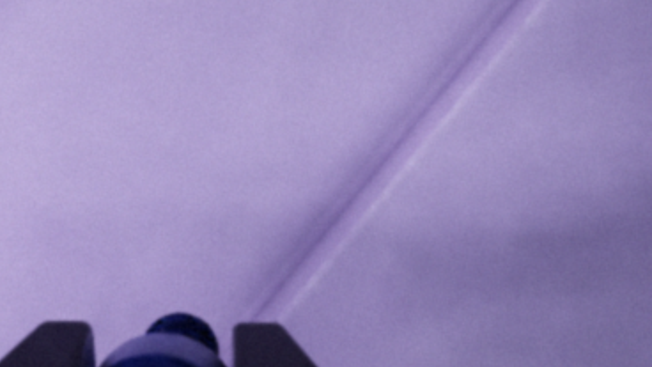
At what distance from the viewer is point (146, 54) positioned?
0.427ft

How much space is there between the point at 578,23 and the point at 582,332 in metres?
0.040

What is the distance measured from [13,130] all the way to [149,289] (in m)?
0.030

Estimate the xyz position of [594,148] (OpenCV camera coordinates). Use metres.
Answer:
(0.034, -0.004, 0.124)

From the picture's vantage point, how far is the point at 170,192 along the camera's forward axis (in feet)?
0.437

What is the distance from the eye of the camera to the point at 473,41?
134mm

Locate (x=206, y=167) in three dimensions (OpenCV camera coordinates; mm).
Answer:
(-17, -2, 133)

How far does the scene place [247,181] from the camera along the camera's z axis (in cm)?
13.4

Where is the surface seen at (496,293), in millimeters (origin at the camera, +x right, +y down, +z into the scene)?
(22, 14, 125)

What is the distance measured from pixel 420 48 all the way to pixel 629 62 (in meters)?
0.027

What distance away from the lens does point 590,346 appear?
127mm

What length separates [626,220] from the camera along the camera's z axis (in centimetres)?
12.6

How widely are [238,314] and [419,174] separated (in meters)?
0.035

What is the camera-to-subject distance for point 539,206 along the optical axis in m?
0.124

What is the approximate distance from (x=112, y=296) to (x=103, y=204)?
1.4cm

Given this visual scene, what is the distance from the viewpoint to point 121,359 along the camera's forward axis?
0.069m

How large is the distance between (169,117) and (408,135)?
1.33 inches

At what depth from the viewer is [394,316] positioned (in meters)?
0.124
